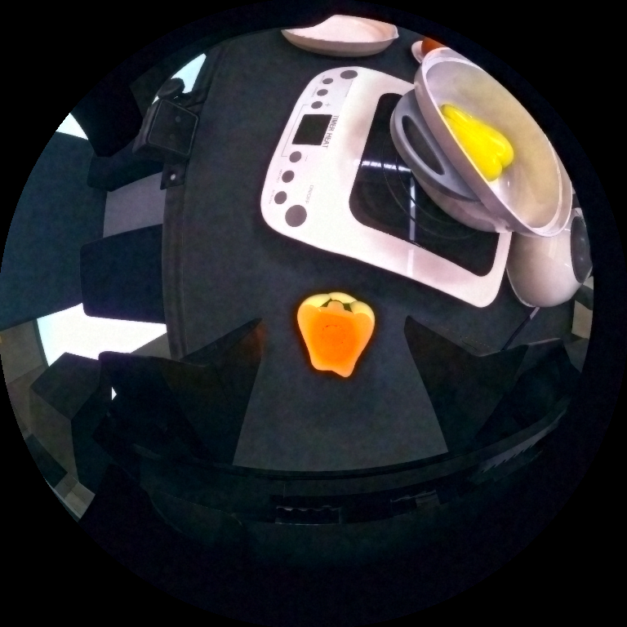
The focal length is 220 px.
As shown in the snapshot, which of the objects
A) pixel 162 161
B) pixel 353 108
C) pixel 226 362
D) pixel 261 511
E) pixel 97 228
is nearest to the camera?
pixel 261 511

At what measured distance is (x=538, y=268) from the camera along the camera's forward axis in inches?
4.16

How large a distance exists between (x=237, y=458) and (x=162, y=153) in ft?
1.018

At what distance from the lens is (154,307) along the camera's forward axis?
0.300m

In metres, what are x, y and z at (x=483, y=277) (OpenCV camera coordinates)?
(0.120, -0.025, 0.119)

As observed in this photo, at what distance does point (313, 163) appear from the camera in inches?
4.23

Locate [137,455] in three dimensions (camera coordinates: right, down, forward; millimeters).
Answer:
(-49, 39, 37)

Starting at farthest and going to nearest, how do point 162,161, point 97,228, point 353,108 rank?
1. point 97,228
2. point 162,161
3. point 353,108

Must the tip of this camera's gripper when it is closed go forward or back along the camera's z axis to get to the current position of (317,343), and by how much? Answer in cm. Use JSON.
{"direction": "forward", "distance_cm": 3.6}

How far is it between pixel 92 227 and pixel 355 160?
0.656 meters

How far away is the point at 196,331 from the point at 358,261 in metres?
0.145

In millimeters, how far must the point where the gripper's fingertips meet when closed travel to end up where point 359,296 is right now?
55

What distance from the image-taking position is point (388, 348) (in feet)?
0.554

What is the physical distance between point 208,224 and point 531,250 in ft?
0.857

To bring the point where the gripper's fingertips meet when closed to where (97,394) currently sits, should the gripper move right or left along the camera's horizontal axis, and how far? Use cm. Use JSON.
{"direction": "left", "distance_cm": 5.6}

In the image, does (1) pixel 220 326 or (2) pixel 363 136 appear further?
(1) pixel 220 326

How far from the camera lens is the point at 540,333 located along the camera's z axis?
0.164m

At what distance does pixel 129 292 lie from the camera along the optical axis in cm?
29.5

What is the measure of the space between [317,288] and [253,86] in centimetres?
20.2

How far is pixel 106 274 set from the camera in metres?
0.287

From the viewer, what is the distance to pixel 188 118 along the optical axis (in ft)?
0.353

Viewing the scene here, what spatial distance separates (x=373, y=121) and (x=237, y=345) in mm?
152

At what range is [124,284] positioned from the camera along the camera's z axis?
0.956 ft

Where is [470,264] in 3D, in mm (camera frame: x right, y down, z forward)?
(106, -33, 117)

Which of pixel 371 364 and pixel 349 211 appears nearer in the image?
pixel 349 211

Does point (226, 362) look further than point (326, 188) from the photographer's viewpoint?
No

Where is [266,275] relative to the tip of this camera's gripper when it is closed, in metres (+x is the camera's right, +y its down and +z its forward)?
(-0.047, -0.035, 0.044)
